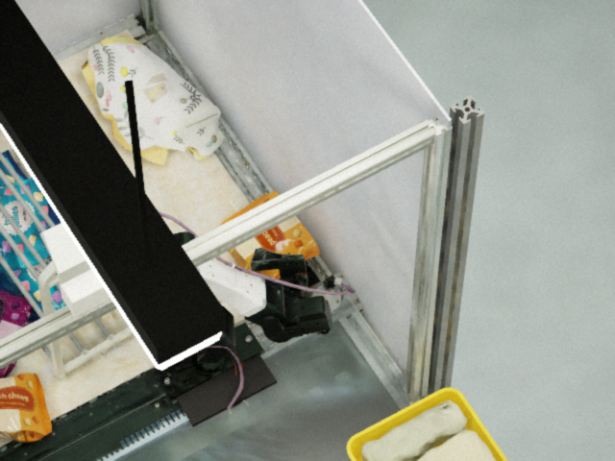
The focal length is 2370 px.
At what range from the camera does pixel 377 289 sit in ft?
14.43

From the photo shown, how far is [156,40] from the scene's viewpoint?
4.91 m

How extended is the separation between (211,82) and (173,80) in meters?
0.08

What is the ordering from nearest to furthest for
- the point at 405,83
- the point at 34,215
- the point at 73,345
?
the point at 405,83
the point at 34,215
the point at 73,345

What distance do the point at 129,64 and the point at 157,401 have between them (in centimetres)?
73.7

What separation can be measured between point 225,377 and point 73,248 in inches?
41.34

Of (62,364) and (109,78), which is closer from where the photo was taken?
(62,364)

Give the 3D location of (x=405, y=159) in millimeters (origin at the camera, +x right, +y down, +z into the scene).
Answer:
(162, -116, 3896)

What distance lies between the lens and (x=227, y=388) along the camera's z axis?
4426 millimetres

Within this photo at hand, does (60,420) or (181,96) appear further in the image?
(181,96)

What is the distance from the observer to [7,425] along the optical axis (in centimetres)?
432.1

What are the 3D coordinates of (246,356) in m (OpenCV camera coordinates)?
(-0.115, 0.238, 4.454)

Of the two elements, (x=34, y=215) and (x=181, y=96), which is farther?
(x=181, y=96)

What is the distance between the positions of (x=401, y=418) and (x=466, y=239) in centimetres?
48.3

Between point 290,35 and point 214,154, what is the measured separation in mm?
610

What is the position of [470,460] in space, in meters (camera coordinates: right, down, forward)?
(0.293, 0.414, 4.257)

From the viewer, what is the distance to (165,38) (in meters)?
4.91

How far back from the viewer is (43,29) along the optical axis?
4754mm

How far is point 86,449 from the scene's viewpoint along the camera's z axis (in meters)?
4.37

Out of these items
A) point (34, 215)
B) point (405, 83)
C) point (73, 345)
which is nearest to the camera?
point (405, 83)

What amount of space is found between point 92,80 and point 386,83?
1.09 meters

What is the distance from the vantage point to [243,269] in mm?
4202

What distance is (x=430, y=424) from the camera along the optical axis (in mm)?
4301
